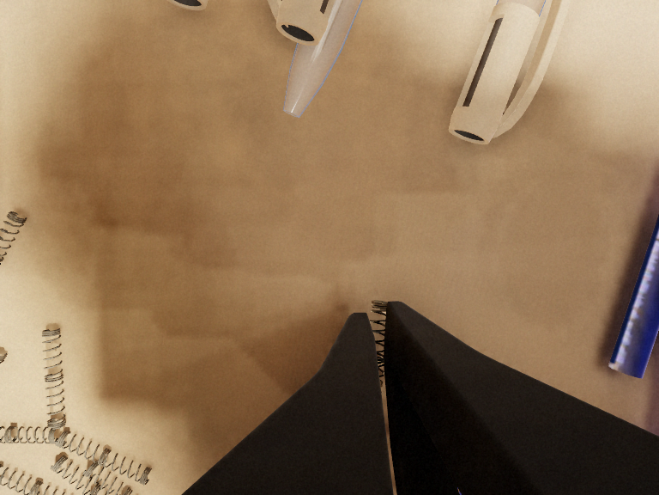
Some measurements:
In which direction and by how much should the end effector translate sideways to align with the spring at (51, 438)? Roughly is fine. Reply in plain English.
The side-to-side move that centers the gripper on the spring at (51, 438) is 8 cm left.

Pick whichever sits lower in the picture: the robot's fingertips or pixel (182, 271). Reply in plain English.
In the picture, the robot's fingertips appear lower than pixel (182, 271).

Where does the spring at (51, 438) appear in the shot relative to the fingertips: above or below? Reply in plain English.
The spring at (51, 438) appears below the fingertips in the shot.

